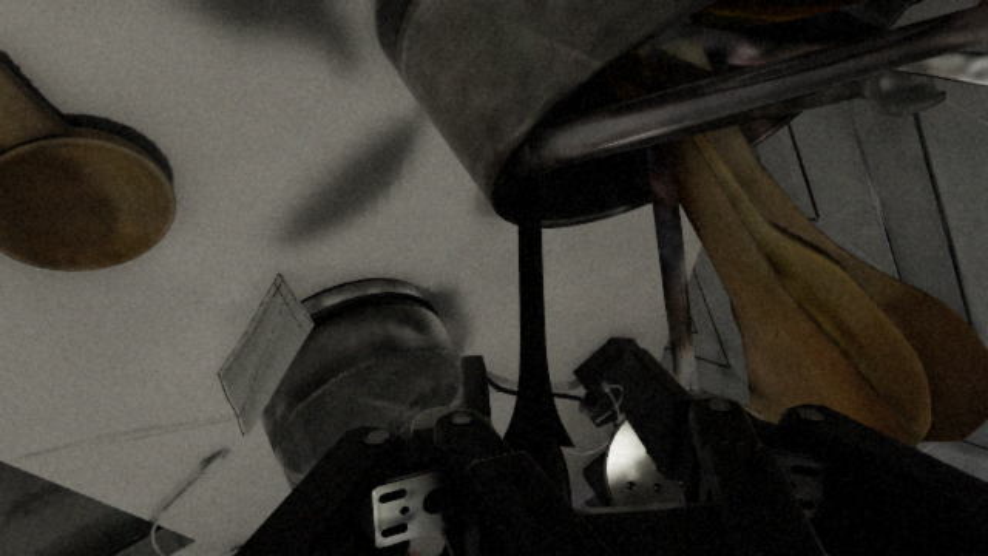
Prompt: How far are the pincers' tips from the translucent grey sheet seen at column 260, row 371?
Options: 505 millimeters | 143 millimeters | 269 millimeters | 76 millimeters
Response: 269 millimeters

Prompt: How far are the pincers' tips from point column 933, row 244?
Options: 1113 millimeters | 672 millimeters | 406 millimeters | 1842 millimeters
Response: 406 millimeters

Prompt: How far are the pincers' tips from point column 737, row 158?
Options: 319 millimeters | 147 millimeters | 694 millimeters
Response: 147 millimeters

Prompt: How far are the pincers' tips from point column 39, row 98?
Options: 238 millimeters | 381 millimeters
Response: 238 millimeters

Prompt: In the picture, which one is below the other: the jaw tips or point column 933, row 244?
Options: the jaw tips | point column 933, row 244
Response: the jaw tips

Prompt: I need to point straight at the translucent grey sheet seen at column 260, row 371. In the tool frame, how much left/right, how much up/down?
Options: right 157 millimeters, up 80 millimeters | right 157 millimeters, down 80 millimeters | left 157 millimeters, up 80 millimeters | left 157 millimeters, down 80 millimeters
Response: left 157 millimeters, down 80 millimeters

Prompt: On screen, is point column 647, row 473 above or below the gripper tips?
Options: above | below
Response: below

